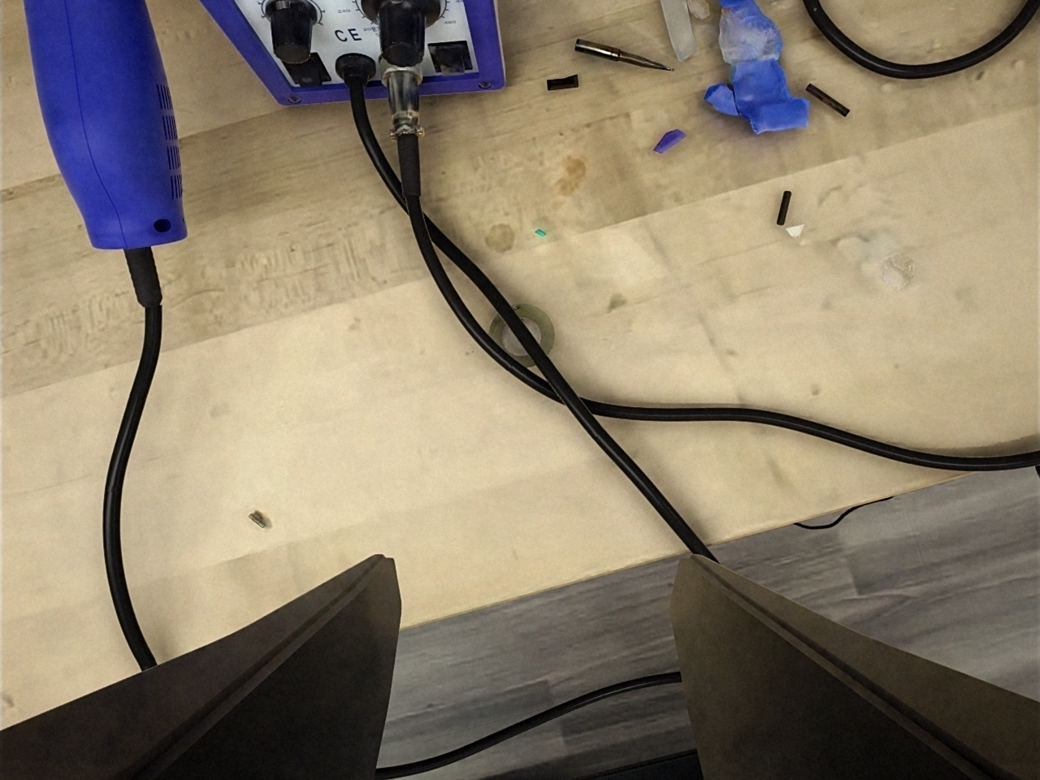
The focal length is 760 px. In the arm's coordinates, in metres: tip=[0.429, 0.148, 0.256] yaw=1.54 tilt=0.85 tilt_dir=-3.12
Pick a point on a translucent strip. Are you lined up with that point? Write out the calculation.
Translucent strip: at (680, 25)
Spot straight below the gripper: (556, 528)
Gap right in the image: about 0.054 m
Gap up in the image: about 0.213 m
Image right, in the arm's axes = (cos(yaw), sin(yaw)) = (cos(1.54), sin(1.54)) = (0.031, 1.000)
Image up, in the arm's axes = (-sin(yaw), cos(yaw)) = (-1.000, 0.031)
Move = gap right * image right + gap up * image up = 0.054 * (0.031, 1.000) + 0.213 * (-1.000, 0.031) = (-0.211, 0.061) m
Target = tip + move = (0.429, 0.148) + (-0.211, 0.061) = (0.218, 0.209) m
Length of the move = sqrt((-0.211)^2 + 0.061^2) = 0.220 m
Lined up (within 0.02 m)? 0.220 >= 0.02, so no
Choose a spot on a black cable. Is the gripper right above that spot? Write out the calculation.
Black cable: at (132, 413)
Spot straight below the gripper: (556, 528)
Gap right in the image: about -0.152 m
Gap up in the image: about 0.042 m
Image right, in the arm's axes = (cos(yaw), sin(yaw)) = (cos(1.54), sin(1.54)) = (0.031, 1.000)
Image up, in the arm's axes = (-sin(yaw), cos(yaw)) = (-1.000, 0.031)
Move = gap right * image right + gap up * image up = -0.152 * (0.031, 1.000) + 0.042 * (-1.000, 0.031) = (-0.047, -0.151) m
Target = tip + move = (0.429, 0.148) + (-0.047, -0.151) = (0.382, -0.003) m
Length of the move = sqrt((-0.047)^2 + (-0.151)^2) = 0.158 m
Lined up (within 0.02 m)? 0.158 >= 0.02, so no
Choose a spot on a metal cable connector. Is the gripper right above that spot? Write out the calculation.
Metal cable connector: at (404, 110)
Spot straight below the gripper: (556, 528)
Gap right in the image: about -0.057 m
Gap up in the image: about 0.160 m
Image right, in the arm's axes = (cos(yaw), sin(yaw)) = (cos(1.54), sin(1.54)) = (0.031, 1.000)
Image up, in the arm's axes = (-sin(yaw), cos(yaw)) = (-1.000, 0.031)
Move = gap right * image right + gap up * image up = -0.057 * (0.031, 1.000) + 0.160 * (-1.000, 0.031) = (-0.162, -0.052) m
Target = tip + move = (0.429, 0.148) + (-0.162, -0.052) = (0.267, 0.096) m
Length of the move = sqrt((-0.162)^2 + (-0.052)^2) = 0.170 m
Lined up (within 0.02 m)? 0.170 >= 0.02, so no
